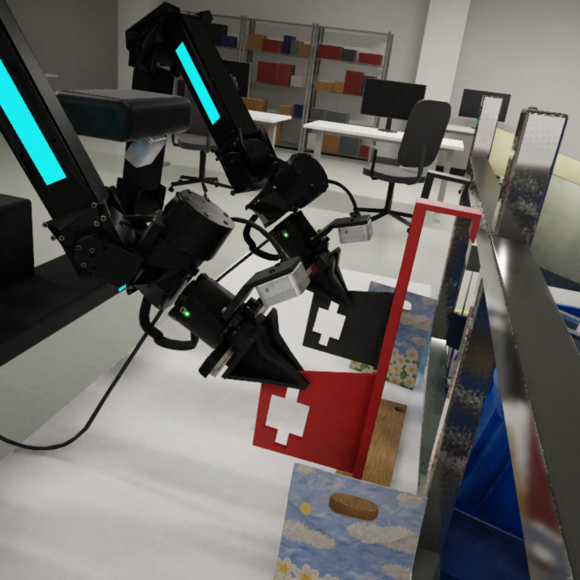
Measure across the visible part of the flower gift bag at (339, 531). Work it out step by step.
Physical size ≈ 11.8 cm
Endpoints: (284, 520), (416, 546)
Size in the image = √((416 − 284)² + (546 − 520)²) = 135 px
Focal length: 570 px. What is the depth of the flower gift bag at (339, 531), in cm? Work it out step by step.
Distance from the camera = focal length × physical size ÷ size in the image = 570 × 11.8 ÷ 135 = 49.8 cm
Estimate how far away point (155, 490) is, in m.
0.68
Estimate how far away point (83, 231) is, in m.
0.53
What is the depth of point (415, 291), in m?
1.43
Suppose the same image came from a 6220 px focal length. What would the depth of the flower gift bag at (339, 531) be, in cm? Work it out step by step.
Distance from the camera = focal length × physical size ÷ size in the image = 6220 × 11.8 ÷ 135 = 543.7 cm
